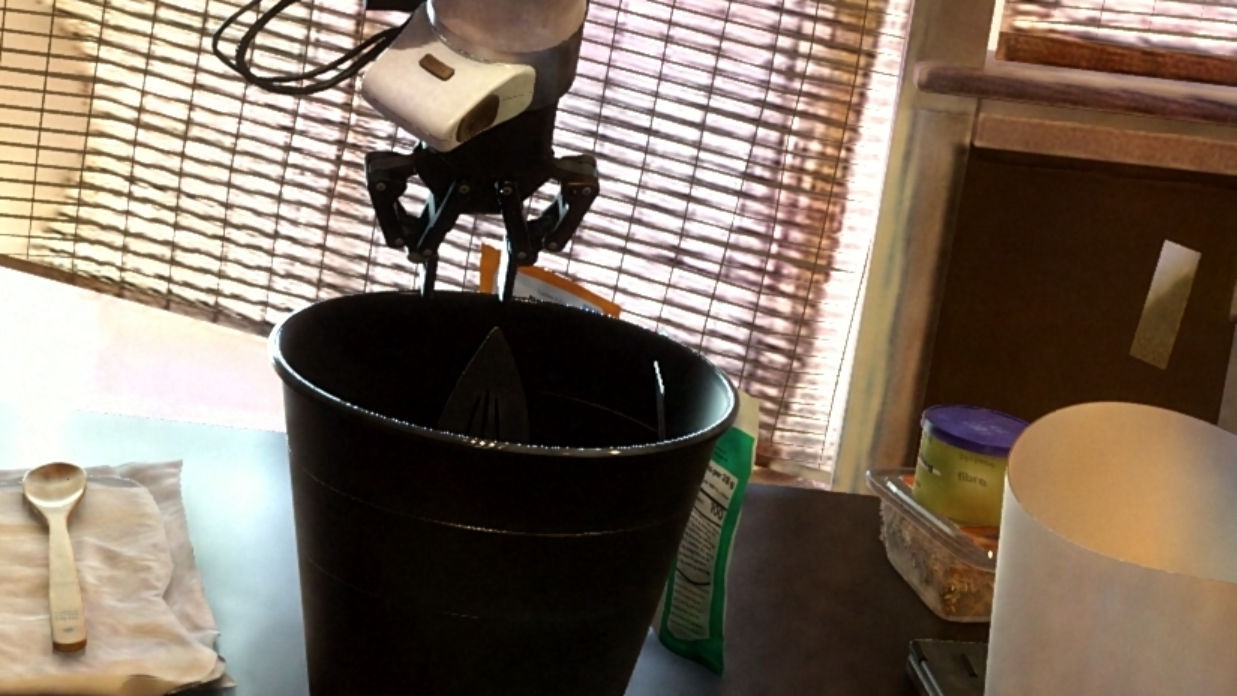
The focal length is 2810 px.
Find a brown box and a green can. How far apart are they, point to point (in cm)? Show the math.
Brown box: pixel (1156, 338), depth ≈ 212.9 cm
Green can: pixel (972, 474), depth ≈ 208.2 cm
Difference in the image plane ≈ 17.8 cm
Depth difference = 212.9 - 208.2 = 4.7 cm
Distance = √(difference in the image plane² + depth difference²) = √(17.8² + 4.7²) = 18.4 cm
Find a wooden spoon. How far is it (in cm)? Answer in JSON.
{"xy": [66, 488], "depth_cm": 204.8}
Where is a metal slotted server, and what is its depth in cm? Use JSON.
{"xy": [485, 369], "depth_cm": 177.4}
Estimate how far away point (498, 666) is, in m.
1.601
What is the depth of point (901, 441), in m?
2.873
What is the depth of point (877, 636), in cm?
202.7
